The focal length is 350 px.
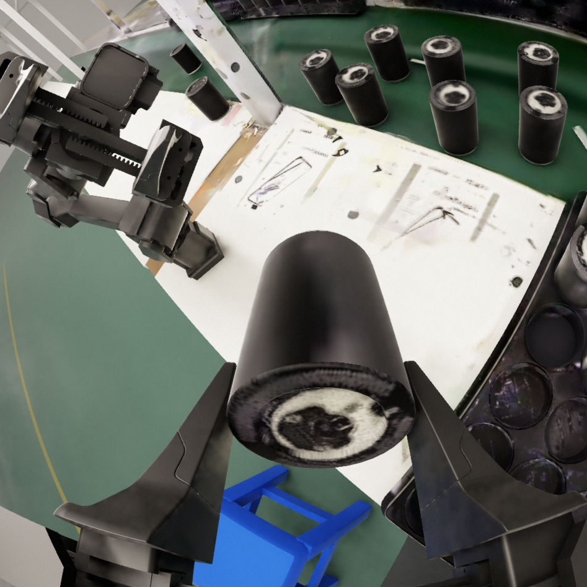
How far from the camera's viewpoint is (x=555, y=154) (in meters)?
0.34

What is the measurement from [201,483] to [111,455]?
1.86 metres

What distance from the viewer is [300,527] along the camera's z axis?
1.01 meters

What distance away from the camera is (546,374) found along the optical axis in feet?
0.88

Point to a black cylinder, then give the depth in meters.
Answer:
(280, 407), 0.105 meters

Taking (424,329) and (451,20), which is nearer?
(424,329)

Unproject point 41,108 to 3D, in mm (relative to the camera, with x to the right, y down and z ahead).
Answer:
(-181, -126, 178)

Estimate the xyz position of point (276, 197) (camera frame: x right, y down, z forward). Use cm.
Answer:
(-2.8, -15.0, 53.3)

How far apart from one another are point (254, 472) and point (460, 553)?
4.051 feet

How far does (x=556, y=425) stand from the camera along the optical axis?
26.5cm

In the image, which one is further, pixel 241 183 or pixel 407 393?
pixel 241 183

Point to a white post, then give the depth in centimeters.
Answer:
(227,57), 46.7 centimeters

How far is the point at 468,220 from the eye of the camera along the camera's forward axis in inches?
14.95

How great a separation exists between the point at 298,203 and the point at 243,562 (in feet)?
2.58

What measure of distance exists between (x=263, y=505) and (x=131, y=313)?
118.5cm

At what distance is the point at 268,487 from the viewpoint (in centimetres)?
94.3

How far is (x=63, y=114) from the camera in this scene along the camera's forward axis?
19.0cm

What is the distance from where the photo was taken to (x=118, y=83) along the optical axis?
221 mm

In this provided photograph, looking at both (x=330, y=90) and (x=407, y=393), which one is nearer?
(x=407, y=393)
